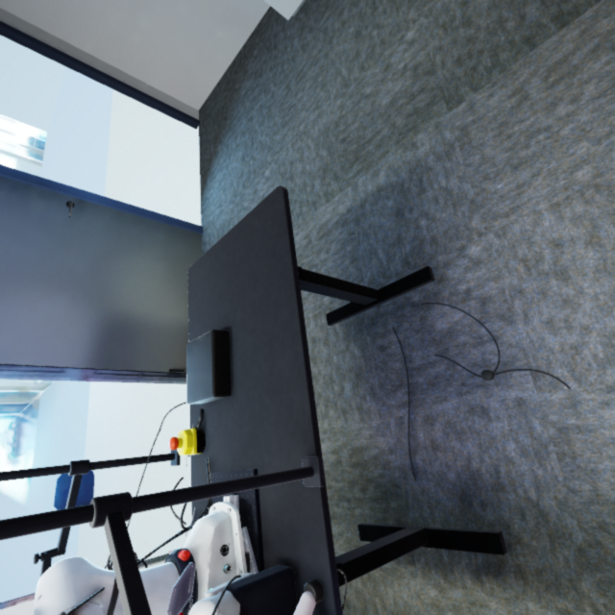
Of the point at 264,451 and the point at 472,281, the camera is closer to the point at 264,451.
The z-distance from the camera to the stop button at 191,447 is 116 cm.
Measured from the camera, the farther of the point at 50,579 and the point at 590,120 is the point at 590,120.
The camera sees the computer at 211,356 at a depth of 112 cm.
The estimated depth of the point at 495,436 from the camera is 134 cm.
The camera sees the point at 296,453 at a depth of 88 cm.
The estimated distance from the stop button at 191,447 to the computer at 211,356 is 29 cm.
